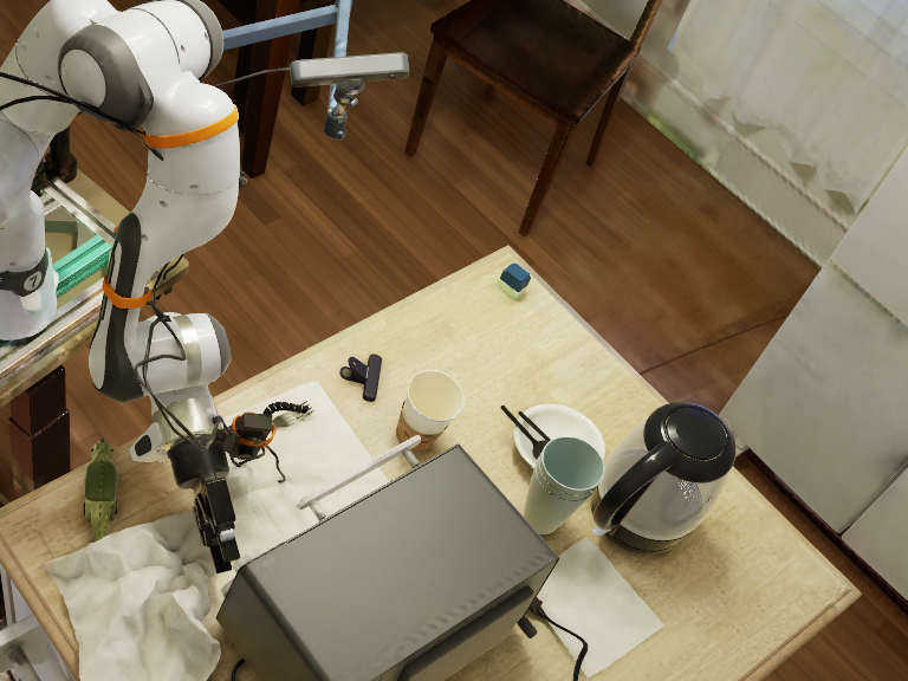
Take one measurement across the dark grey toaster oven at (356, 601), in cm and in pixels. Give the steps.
Physical size: about 39.7 cm
Endpoints: (247, 662), (518, 511)
Size in the image = sqrt((518 - 247)^2 + (662 - 511)^2) = 310 px
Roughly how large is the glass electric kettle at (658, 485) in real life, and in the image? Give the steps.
Physical size: about 23.6 cm
Endpoints: (629, 545), (699, 404)
Size in the image = sqrt((699 - 629)^2 + (545 - 404)^2) = 157 px
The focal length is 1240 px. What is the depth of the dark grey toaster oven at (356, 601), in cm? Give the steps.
Depth = focal length * physical size / size in the image = 1240 * 39.7 / 310 = 158.8 cm
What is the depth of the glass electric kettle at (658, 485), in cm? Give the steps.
Depth = focal length * physical size / size in the image = 1240 * 23.6 / 157 = 186.4 cm
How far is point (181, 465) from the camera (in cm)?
164.6
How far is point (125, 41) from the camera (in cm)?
138.2
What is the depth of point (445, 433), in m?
1.920
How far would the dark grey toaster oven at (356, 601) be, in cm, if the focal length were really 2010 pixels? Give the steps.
Depth = focal length * physical size / size in the image = 2010 * 39.7 / 310 = 257.4 cm
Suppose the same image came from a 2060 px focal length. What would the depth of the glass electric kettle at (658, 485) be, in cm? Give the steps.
Depth = focal length * physical size / size in the image = 2060 * 23.6 / 157 = 309.7 cm
